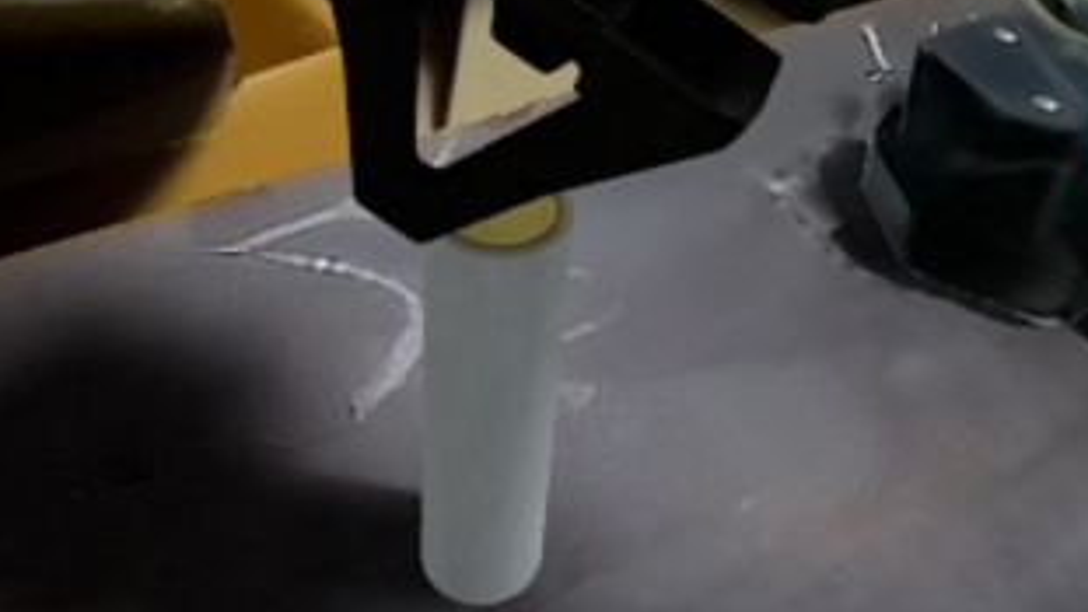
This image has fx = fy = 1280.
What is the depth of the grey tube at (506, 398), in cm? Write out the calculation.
True size ≈ 2.8 cm
Endpoints: (424, 398), (556, 398)
Size in the image = 556 - 424 = 132 px
Depth = focal length · true size / size in the image = 1280 · 2.8 / 132 = 27.2 cm
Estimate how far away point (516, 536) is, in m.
0.292
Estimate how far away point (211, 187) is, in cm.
74.9
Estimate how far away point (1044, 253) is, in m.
0.390
